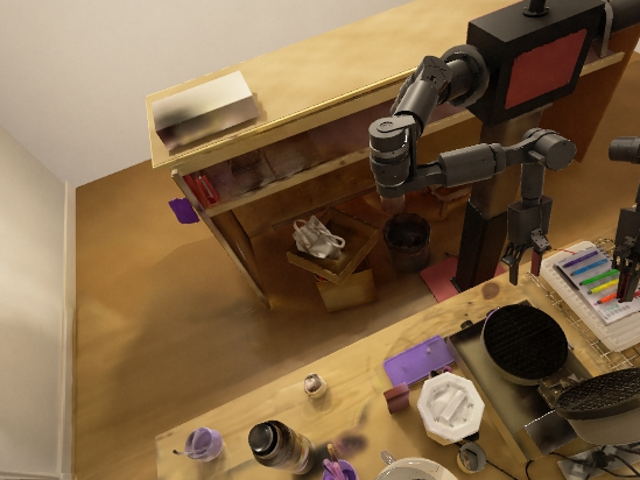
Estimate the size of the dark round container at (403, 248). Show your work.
Real span ≈ 36.4 cm
Edge pixels: (406, 213), (406, 270)
Span in the image = 270 - 213 = 57 px
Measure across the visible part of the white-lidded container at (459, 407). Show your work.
Real span ≈ 13.5 cm
Edge pixels: (417, 403), (482, 415)
Span in the image = sqrt((482 - 417)^2 + (415 - 403)^2) = 66 px
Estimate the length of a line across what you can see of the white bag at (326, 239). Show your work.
Real span ≈ 25.4 cm
Edge pixels: (296, 229), (343, 245)
Span in the image = sqrt((343 - 296)^2 + (245 - 229)^2) = 50 px
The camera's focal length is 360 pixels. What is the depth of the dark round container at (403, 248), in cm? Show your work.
Distance from the camera = focal length * real span / span in the image = 360 * 36.4 / 57 = 229.9 cm
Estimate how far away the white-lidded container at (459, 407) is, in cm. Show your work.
Distance from the camera = focal length * real span / span in the image = 360 * 13.5 / 66 = 73.6 cm
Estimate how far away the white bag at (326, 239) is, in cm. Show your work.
Distance from the camera = focal length * real span / span in the image = 360 * 25.4 / 50 = 182.9 cm
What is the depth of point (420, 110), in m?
0.750
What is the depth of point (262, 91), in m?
1.685
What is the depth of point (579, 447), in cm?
88.2
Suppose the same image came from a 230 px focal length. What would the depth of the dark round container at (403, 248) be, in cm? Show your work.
Distance from the camera = focal length * real span / span in the image = 230 * 36.4 / 57 = 146.9 cm
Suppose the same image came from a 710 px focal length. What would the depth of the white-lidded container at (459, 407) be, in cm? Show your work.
Distance from the camera = focal length * real span / span in the image = 710 * 13.5 / 66 = 145.2 cm
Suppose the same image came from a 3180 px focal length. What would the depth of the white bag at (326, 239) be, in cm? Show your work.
Distance from the camera = focal length * real span / span in the image = 3180 * 25.4 / 50 = 1615.4 cm
